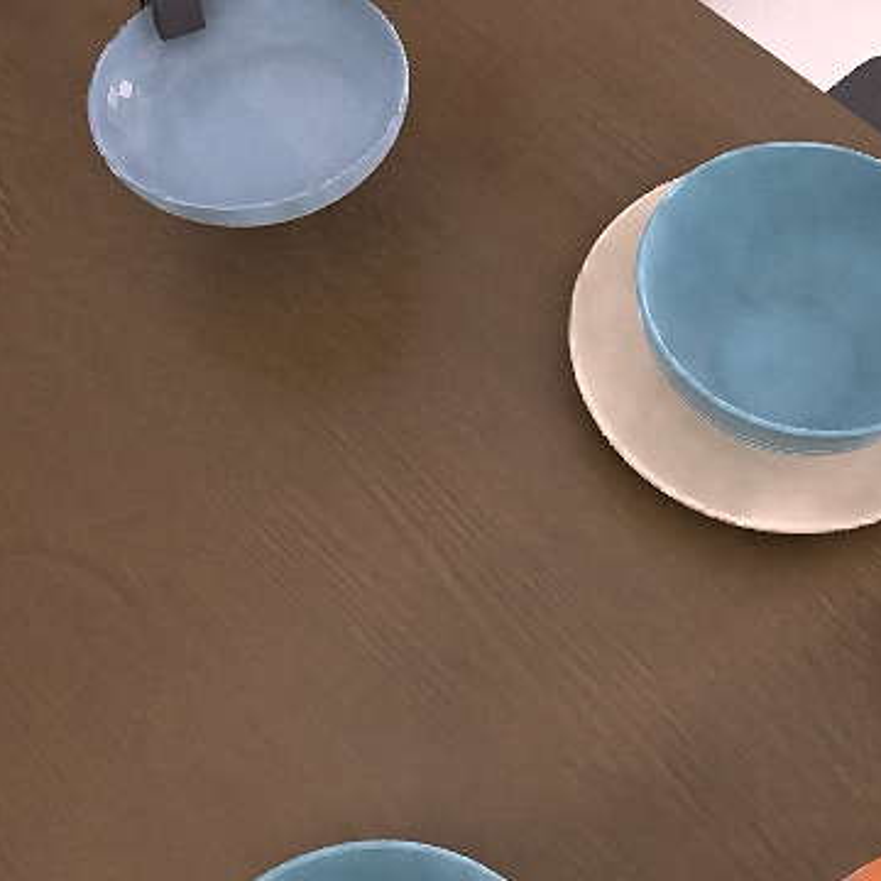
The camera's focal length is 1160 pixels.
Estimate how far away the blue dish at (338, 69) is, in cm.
50.5
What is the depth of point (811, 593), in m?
0.487
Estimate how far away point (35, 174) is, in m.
0.572
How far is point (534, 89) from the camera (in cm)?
60.5
